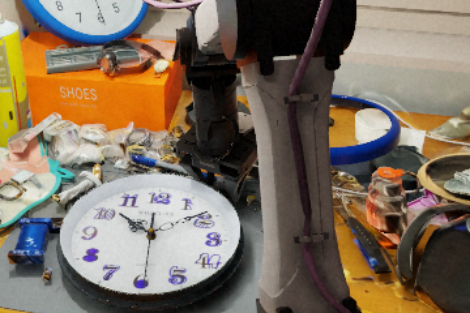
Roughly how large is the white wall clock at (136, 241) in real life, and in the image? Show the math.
Physical size: about 23.1 cm
Opposite edges: (57, 241), (244, 241)
Apparent size = 244 - 57 = 187 px
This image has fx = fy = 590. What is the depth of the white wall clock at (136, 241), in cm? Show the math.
Distance = focal length * physical size / apparent size = 590 * 23.1 / 187 = 72.9 cm
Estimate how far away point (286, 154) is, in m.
0.437
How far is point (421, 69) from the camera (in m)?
1.039
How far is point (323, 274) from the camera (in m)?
0.445
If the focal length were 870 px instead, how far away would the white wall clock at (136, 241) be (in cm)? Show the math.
Distance = focal length * physical size / apparent size = 870 * 23.1 / 187 = 107.5 cm
